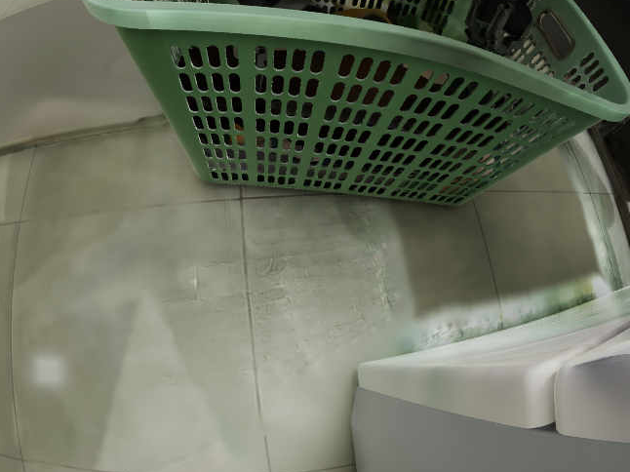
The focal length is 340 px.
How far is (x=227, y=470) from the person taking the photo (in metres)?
0.354

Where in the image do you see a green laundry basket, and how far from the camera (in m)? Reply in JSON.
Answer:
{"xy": [340, 36], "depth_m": 0.195}

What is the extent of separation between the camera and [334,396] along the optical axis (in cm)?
40.9

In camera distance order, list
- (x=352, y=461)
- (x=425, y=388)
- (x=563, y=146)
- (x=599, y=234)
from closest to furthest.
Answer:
(x=425, y=388)
(x=352, y=461)
(x=599, y=234)
(x=563, y=146)

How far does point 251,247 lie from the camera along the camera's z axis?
46.0 centimetres

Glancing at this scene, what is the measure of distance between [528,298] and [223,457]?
0.531m

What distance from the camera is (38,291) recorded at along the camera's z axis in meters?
0.385

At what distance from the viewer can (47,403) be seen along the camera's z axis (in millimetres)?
334

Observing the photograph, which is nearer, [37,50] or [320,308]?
[320,308]

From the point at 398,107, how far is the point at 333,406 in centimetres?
35.9

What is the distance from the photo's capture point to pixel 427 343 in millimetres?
451

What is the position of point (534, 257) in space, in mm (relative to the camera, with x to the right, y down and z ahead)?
(400, 37, 530)

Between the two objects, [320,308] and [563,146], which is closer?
[320,308]

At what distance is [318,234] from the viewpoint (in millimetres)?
481

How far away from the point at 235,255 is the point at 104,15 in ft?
1.117

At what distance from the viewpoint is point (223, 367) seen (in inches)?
15.79

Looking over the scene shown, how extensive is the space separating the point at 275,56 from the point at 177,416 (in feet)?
1.676

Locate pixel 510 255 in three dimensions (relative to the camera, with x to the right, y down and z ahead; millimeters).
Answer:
(338, 31, 522)
